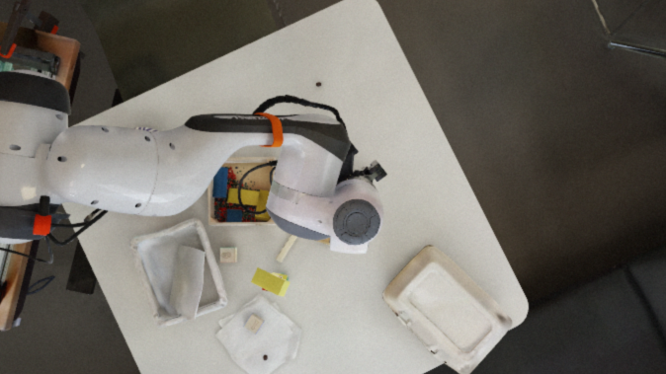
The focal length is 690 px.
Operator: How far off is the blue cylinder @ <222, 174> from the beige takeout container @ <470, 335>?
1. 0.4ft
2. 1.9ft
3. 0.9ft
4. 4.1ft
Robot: 2.
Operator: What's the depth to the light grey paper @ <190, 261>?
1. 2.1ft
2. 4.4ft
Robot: 2.
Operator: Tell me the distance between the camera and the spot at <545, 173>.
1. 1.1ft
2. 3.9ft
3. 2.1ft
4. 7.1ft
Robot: 4.
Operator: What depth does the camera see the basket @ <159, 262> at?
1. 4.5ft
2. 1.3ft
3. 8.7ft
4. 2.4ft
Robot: 1.
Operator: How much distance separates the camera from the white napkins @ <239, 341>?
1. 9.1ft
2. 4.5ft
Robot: 2.
